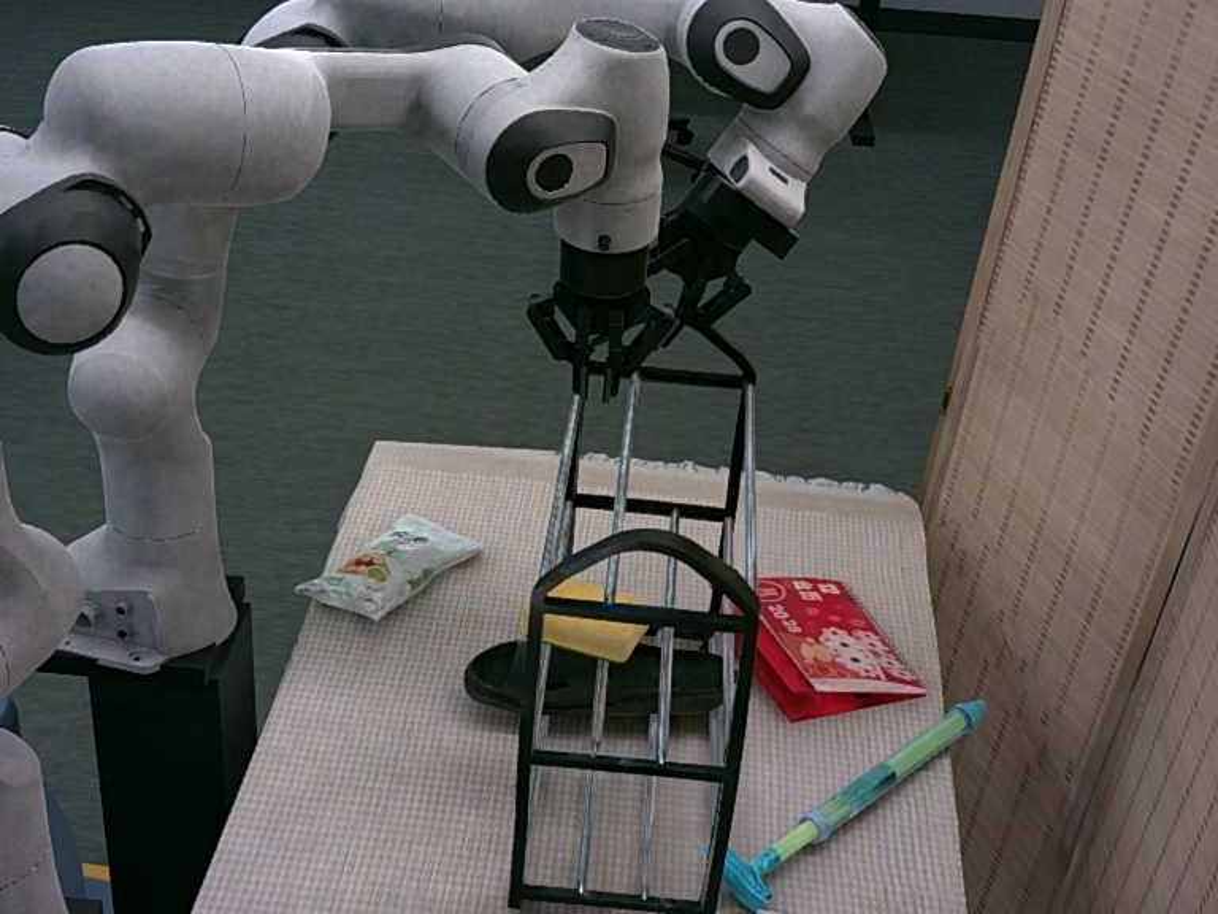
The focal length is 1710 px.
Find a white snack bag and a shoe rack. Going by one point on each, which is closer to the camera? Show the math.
White snack bag: pixel (395, 568), depth ≈ 192.2 cm
Shoe rack: pixel (722, 578), depth ≈ 134.5 cm
Depths: 134.5 < 192.2
Answer: shoe rack
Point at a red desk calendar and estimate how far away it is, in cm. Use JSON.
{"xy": [809, 657], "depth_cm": 182.7}
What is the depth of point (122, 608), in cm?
175.3
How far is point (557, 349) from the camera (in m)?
1.50
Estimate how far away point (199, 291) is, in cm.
166.1
